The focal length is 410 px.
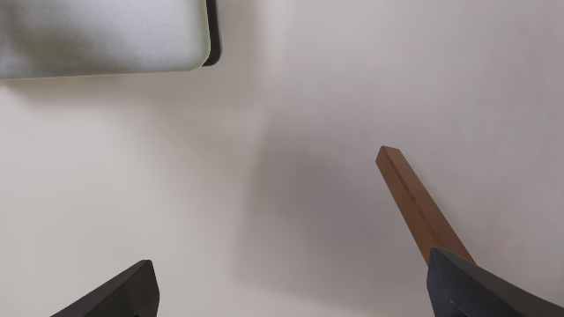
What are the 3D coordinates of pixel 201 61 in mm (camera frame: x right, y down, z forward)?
(-124, -150, 624)

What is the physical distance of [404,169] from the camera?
0.779m

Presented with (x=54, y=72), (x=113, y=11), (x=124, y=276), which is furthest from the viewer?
(x=54, y=72)

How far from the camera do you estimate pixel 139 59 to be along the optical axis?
23.73 inches

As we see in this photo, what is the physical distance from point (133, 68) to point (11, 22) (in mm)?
175

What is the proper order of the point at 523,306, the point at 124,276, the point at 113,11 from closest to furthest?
the point at 523,306
the point at 124,276
the point at 113,11

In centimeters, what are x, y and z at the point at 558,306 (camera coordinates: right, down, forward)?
(4.9, 2.6, 7.2)

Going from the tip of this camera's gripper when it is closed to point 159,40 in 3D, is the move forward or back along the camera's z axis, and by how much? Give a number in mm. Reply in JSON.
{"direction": "forward", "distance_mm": 475}

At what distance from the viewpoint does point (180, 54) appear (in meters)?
0.599

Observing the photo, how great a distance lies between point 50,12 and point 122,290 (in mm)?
609

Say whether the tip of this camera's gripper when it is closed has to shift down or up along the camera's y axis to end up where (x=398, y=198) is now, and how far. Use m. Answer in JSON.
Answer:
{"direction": "down", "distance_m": 0.040}

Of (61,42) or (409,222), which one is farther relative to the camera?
(409,222)

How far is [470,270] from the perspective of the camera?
91 millimetres

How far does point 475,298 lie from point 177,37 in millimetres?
576

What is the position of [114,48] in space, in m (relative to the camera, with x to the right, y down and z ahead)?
(-0.246, -0.161, 0.595)

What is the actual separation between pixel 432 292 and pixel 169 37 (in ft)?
1.839

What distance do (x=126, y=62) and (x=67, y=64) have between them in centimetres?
8.8

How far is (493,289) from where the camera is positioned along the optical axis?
0.264ft

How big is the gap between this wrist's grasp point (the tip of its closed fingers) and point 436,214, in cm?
57.8

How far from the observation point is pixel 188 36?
1.942 feet

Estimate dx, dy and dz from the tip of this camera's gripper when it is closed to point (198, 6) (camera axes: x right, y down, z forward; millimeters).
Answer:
(-124, -253, 475)

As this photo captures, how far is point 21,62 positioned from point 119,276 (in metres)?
0.636

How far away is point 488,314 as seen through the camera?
0.080 m

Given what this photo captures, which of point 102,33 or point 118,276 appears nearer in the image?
point 118,276

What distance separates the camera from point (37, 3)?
56.8 centimetres

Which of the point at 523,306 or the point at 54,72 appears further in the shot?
the point at 54,72

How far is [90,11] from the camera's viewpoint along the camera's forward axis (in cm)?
57.3
